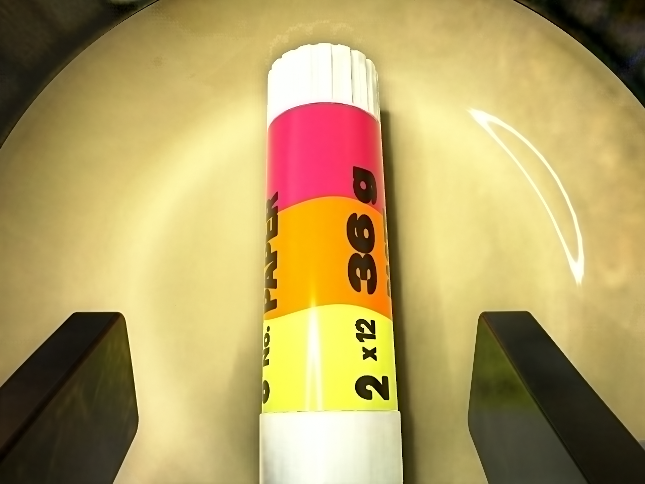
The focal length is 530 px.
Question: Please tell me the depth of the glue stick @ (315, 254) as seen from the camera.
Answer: 11.0cm

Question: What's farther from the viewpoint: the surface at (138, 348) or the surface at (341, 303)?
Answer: the surface at (138, 348)

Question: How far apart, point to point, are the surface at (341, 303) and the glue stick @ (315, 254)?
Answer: 1.2cm

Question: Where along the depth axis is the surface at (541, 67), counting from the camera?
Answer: 13.8cm

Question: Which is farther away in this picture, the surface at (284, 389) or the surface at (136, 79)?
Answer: the surface at (136, 79)

